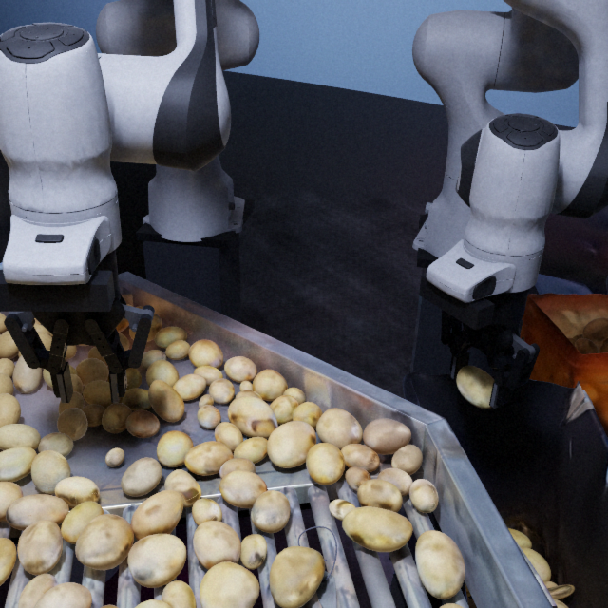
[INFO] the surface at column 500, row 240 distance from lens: 72.4cm
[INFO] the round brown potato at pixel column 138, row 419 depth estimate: 75.0cm
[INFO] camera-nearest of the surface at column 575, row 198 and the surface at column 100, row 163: the surface at column 100, row 163
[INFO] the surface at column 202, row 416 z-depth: 76.6cm
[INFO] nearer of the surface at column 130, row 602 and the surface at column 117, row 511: the surface at column 130, row 602
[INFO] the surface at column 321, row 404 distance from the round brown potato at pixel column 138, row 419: 21.2cm
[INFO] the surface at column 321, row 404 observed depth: 80.6cm
